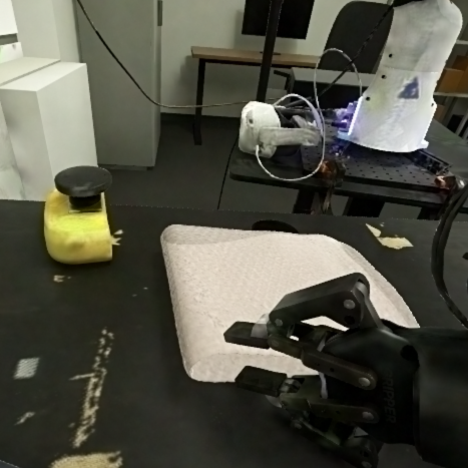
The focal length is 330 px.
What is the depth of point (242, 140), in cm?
71.6
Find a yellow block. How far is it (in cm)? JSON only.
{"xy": [84, 184], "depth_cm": 39.7}
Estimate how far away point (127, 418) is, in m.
0.26
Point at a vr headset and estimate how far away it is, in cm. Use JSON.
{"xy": [277, 128], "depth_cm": 66.8}
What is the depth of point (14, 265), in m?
0.40
